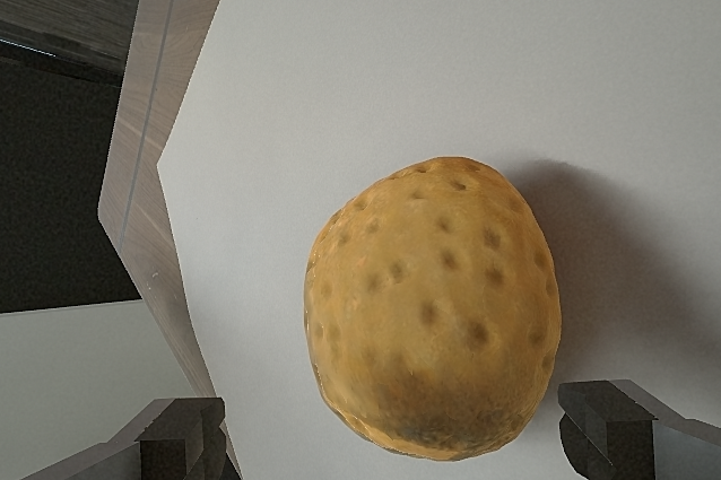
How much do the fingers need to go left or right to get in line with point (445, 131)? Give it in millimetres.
right: 36

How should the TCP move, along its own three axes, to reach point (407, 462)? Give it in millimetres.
right: 14 / down: 89 / forward: 108

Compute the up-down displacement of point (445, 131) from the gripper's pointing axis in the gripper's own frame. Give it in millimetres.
up: 87

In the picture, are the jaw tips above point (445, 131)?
no

